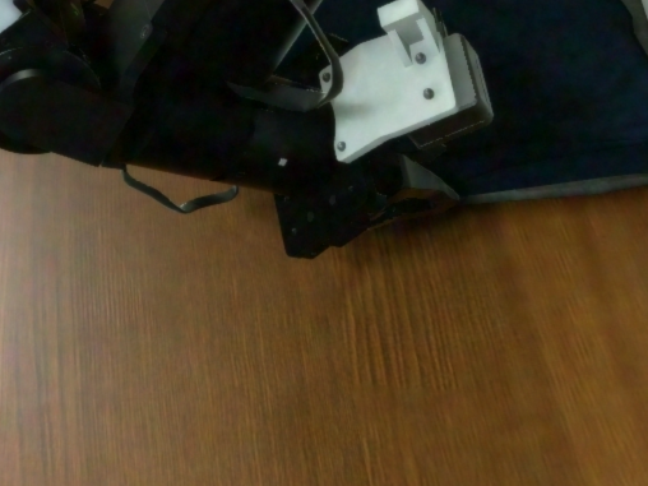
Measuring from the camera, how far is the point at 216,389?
69.4 centimetres

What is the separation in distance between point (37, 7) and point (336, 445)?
9.88 inches

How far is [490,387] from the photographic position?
698mm

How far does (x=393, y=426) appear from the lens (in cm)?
67.8

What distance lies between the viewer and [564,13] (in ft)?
2.959

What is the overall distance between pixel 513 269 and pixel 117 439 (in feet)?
0.783

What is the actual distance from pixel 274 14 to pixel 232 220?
0.211 metres

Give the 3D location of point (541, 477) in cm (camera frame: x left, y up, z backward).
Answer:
(-10.5, -11.3, -65.7)

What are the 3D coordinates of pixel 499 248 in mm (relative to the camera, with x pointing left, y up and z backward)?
(-99, -3, -773)

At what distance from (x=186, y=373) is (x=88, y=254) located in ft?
0.343

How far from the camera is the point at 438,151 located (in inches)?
30.28

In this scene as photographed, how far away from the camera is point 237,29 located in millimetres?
598

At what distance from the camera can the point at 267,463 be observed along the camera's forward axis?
0.660 metres

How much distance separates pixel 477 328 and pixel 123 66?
24.3 centimetres

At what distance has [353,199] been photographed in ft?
2.197

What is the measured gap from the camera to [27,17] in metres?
0.563

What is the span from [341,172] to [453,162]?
0.452ft

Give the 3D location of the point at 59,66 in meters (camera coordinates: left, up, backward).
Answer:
(0.110, 0.074, -0.582)
